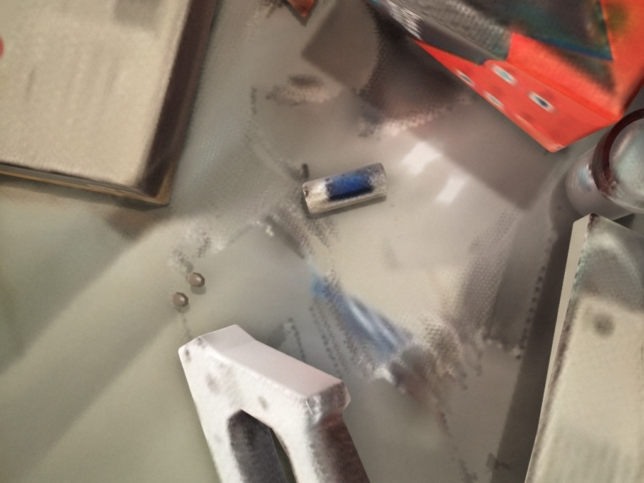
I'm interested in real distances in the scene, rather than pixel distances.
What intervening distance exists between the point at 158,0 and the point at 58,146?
70 mm

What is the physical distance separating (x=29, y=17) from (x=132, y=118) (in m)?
0.061

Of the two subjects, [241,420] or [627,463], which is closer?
[627,463]

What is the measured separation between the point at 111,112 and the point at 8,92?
4.4cm

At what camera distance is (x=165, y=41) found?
28.5 centimetres

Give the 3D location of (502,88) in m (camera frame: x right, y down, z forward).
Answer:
(0.068, -0.058, 0.273)

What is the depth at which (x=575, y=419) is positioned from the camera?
0.250m

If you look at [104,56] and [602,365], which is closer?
[602,365]

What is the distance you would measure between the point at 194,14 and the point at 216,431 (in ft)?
0.547

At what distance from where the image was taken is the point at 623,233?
0.258m

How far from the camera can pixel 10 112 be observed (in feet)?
0.943

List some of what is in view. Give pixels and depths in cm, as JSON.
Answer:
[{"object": "white stapler", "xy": [233, 365], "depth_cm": 26.7}]

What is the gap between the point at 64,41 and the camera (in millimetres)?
289

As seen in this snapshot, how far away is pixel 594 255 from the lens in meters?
0.258

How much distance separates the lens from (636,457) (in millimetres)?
247

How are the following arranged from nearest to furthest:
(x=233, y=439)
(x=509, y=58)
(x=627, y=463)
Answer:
(x=509, y=58)
(x=627, y=463)
(x=233, y=439)

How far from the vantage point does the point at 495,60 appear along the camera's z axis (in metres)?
0.242

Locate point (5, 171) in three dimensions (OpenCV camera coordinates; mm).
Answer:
(-134, -30, 304)
